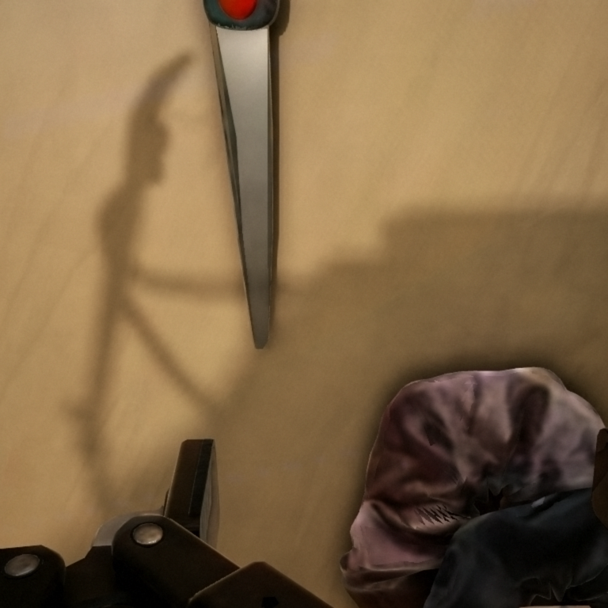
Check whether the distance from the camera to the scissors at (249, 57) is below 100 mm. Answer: no
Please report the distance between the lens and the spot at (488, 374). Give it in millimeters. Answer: 217 mm
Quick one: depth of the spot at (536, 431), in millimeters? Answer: 220 mm
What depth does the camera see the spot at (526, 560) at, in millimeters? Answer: 214 mm
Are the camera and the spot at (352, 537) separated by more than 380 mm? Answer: no
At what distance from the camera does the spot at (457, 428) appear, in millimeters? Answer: 221 mm
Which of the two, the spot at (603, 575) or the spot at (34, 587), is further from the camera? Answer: the spot at (603, 575)
